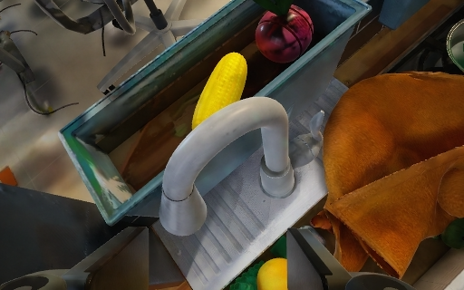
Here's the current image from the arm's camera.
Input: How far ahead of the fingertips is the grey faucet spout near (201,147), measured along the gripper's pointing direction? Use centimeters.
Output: around 5.5cm
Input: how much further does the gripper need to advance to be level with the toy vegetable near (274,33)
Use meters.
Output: around 0.138m
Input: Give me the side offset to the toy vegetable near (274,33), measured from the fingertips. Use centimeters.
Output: right by 4.1cm
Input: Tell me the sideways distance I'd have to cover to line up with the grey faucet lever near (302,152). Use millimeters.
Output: right by 81mm
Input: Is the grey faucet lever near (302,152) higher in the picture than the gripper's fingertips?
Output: yes
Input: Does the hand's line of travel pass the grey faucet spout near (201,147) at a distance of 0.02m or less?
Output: no
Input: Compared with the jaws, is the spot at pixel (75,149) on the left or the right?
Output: left
